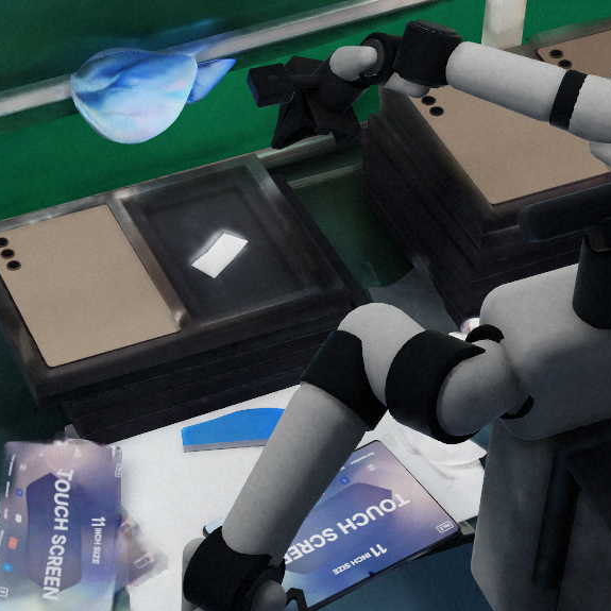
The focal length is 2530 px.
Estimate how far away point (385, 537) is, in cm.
294.2
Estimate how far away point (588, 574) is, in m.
2.44
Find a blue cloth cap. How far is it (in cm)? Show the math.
Location: (132, 84)
Opposite edges: (144, 141), (155, 52)
Size in pixels = √((155 - 144)² + (141 - 52)²) = 90 px
Real size ≈ 10.9 cm
Distance from the camera = focal length × real size / size in pixels = 2530 × 10.9 / 90 = 306.4 cm
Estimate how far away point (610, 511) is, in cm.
235.4
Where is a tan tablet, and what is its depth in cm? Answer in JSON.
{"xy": [90, 271], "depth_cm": 308.8}
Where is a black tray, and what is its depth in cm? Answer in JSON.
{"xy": [230, 256], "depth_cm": 312.0}
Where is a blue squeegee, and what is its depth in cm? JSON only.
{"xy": [227, 429], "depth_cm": 305.5}
